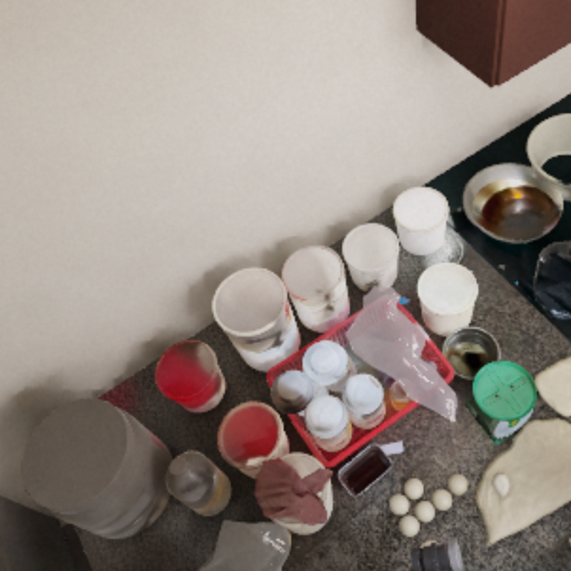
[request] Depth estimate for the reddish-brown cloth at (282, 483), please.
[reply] Around 5.6ft.
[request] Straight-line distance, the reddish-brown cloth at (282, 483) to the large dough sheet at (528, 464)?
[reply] Around 2.2ft.
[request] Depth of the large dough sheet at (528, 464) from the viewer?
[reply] Around 5.9ft.
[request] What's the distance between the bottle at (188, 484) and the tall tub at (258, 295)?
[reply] Around 1.8ft.
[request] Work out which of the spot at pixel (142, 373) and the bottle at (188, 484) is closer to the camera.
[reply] The bottle at (188, 484).
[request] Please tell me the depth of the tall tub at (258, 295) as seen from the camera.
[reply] Around 6.3ft.
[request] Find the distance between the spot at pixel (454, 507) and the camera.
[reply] Around 5.9ft.
